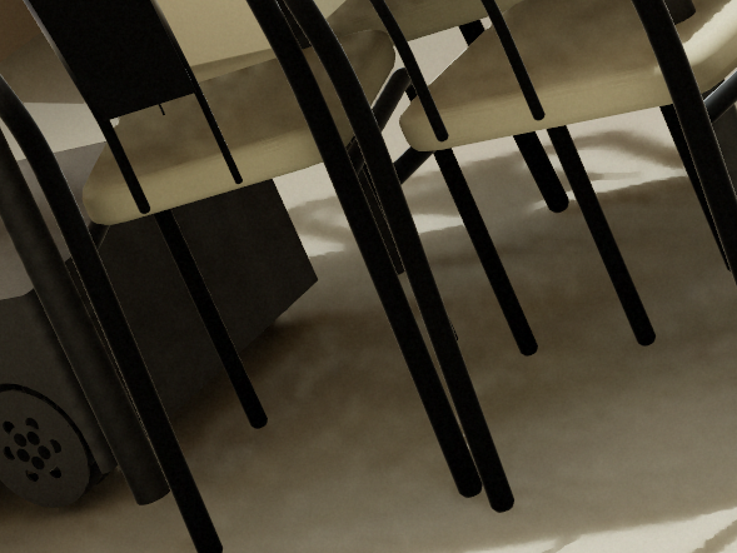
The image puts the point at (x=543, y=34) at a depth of 4.4 m.
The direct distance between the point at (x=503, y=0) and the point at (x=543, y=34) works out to 0.4 m.
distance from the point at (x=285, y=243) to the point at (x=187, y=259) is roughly 0.4 m
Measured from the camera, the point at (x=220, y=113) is 4.7 m away.
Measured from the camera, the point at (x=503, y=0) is 4.8 m away.
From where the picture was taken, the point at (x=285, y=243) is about 5.3 m away.
